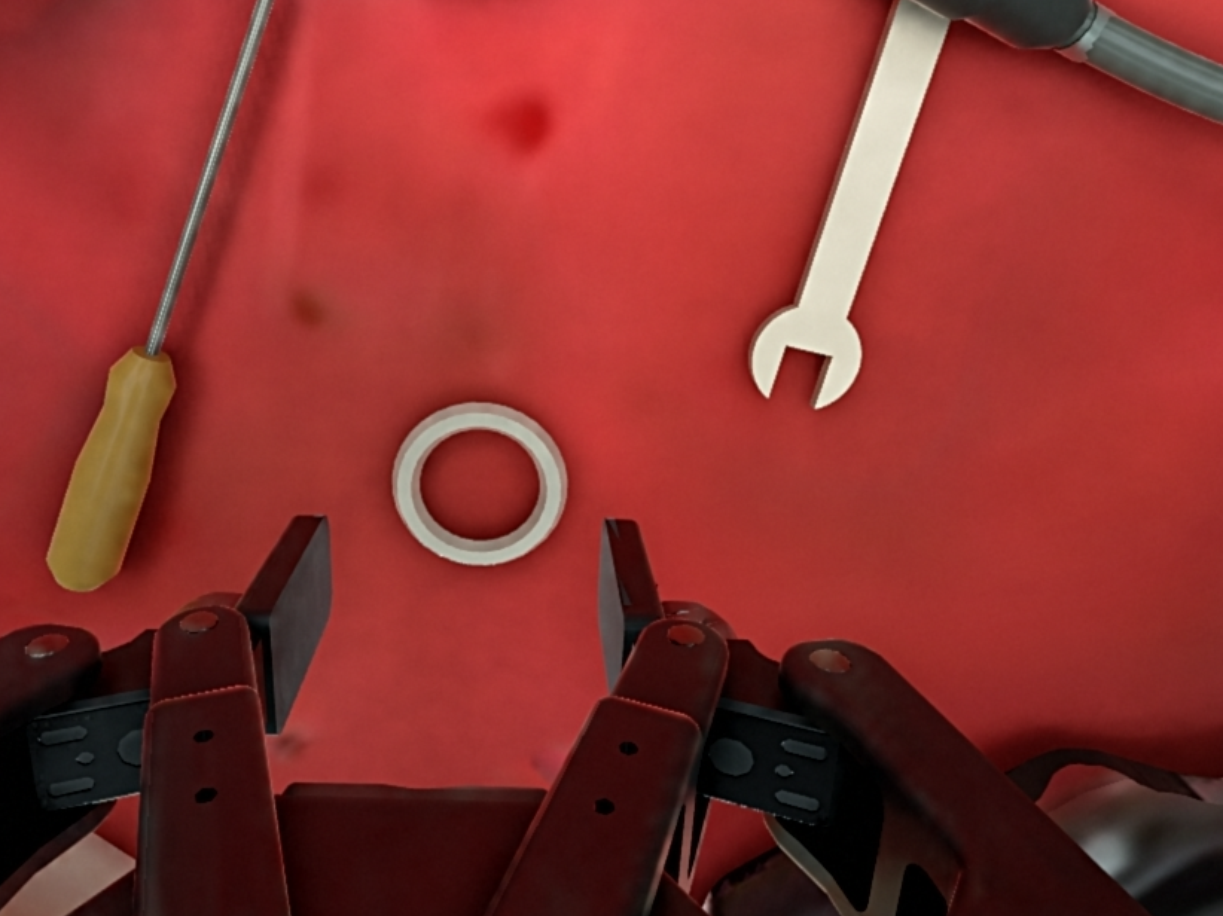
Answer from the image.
the off-white ring at column 420, row 439 how wide
Measure in mm. Answer: Around 40 mm across.
How far do you reckon the combination wrench at column 822, row 299 is from the off-white ring at column 420, row 439? Measure in mm. Answer: approx 94 mm
